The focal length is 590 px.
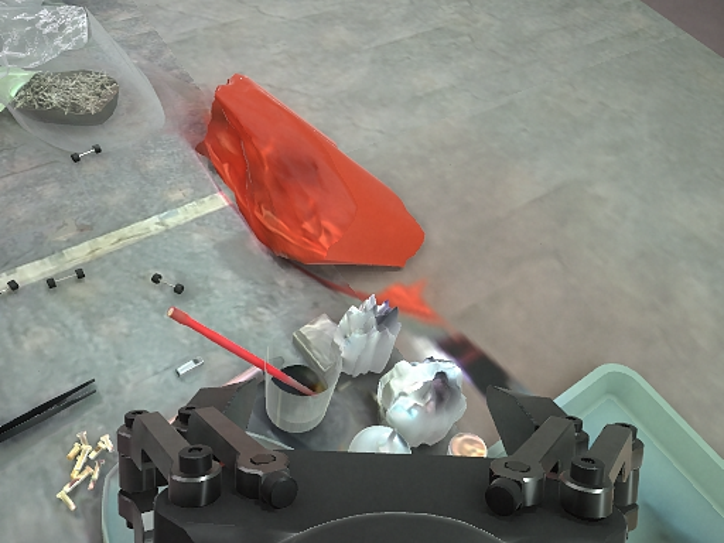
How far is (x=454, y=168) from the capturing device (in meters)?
0.68

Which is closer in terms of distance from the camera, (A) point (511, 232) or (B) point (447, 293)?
(B) point (447, 293)

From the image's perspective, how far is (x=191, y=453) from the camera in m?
0.11

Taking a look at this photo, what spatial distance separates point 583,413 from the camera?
517 millimetres

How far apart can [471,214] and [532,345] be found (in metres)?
0.17

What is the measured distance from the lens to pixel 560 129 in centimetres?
76.1

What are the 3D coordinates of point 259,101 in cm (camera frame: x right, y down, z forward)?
(-10.1, -16.8, 57.9)

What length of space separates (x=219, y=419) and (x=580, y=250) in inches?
22.40

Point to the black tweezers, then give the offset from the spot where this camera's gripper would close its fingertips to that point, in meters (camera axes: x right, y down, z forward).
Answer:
[9, 430], offset (-0.259, 0.070, 0.194)

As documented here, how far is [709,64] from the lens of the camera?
92.1 centimetres

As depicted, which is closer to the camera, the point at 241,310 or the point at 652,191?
the point at 241,310

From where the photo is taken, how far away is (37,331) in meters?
0.49

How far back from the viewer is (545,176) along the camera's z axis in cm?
70.2

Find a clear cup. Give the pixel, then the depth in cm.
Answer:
[289, 372], 47.7 cm

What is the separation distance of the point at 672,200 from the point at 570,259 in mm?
190

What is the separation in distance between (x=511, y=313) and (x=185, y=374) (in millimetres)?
307

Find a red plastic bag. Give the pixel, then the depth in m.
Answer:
(342, 221), 0.546 m

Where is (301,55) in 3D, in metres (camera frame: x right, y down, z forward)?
(-0.078, -0.280, 0.764)

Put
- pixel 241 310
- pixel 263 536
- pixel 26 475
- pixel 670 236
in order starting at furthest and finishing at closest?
pixel 670 236 → pixel 241 310 → pixel 26 475 → pixel 263 536

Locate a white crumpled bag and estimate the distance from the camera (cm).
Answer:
(424,395), 44.5 cm

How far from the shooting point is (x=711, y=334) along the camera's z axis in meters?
0.60
